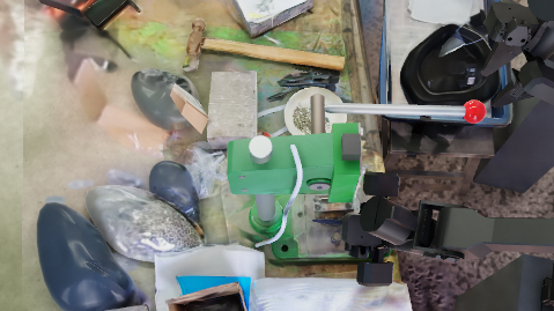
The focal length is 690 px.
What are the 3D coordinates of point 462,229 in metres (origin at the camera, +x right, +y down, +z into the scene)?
(0.260, 0.104, 0.961)

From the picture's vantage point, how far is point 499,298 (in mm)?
1355

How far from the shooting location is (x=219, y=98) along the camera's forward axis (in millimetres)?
1299

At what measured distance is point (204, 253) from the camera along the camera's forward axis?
123.8cm

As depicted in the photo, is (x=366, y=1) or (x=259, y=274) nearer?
(x=259, y=274)

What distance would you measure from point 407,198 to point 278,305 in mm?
745

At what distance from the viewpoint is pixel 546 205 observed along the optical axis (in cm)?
184.0

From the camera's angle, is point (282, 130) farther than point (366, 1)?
No

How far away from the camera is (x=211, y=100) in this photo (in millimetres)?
1299

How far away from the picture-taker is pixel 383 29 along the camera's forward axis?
1.61 m

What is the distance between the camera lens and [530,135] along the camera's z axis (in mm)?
1523

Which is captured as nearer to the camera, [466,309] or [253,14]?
[253,14]

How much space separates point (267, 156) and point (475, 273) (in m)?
1.05

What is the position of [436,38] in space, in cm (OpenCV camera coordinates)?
(36.9, -27.0, 158.3)

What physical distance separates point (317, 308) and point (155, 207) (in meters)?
0.34

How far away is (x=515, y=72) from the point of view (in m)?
0.92

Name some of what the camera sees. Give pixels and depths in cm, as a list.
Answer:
- white sheet [179,266]: 123.6 cm

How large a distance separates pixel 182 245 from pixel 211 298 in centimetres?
10.8
